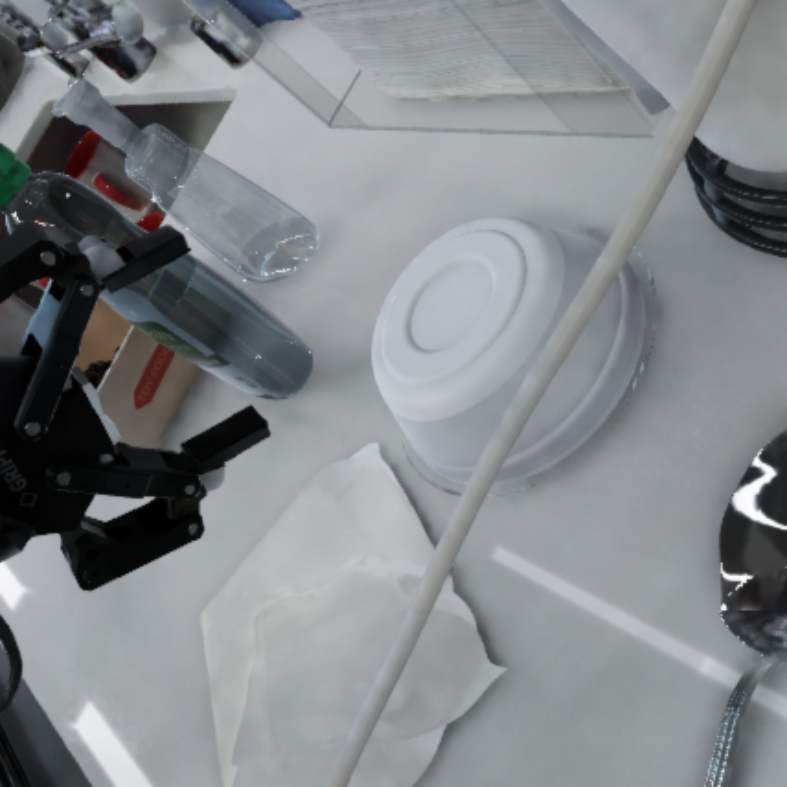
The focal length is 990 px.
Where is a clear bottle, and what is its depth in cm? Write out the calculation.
Pixel: (245, 214)
Endpoints: (182, 176), (301, 268)
Span in the image = √((301 − 182)² + (268 − 176)²) = 150 px
True span ≈ 10.2 cm
Depth = focal length × true span / span in the image = 990 × 10.2 / 150 = 67.3 cm
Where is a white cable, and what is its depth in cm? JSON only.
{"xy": [616, 250], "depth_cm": 30.6}
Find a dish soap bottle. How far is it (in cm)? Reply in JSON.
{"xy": [256, 346], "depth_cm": 57.4}
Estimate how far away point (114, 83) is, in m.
1.172
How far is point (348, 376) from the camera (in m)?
0.587
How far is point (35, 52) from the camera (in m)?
1.259
